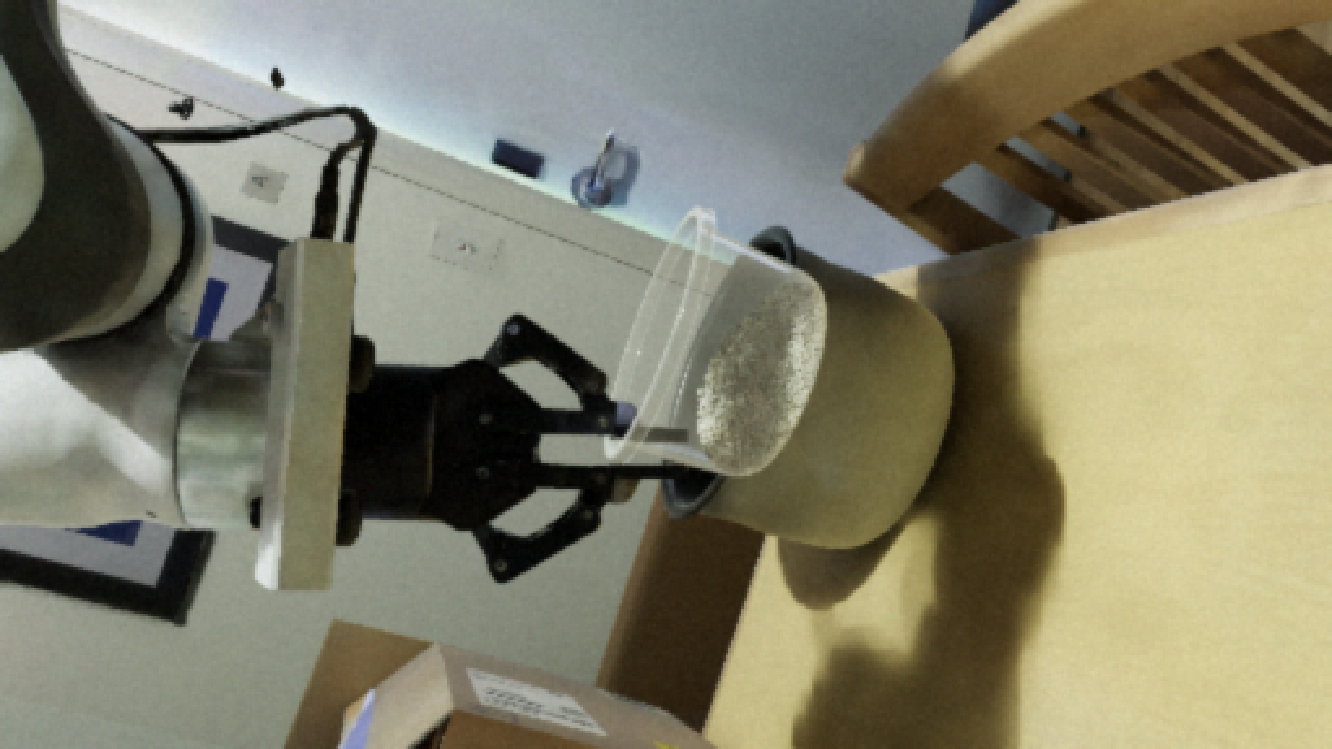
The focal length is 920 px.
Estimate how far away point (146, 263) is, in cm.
35.8
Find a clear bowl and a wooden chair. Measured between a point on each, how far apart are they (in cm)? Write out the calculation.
Clear bowl: at (724, 357), depth ≈ 42.6 cm
Wooden chair: at (1005, 100), depth ≈ 60.8 cm
Offset in the image plane ≈ 26.2 cm
Depth offset = 60.8 − 42.6 = 18.2 cm
Total distance = √(offset in the image plane² + depth offset²) = √(26.2² + 18.2²) = 31.9 cm
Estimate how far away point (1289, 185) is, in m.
0.448
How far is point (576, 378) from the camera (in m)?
0.456
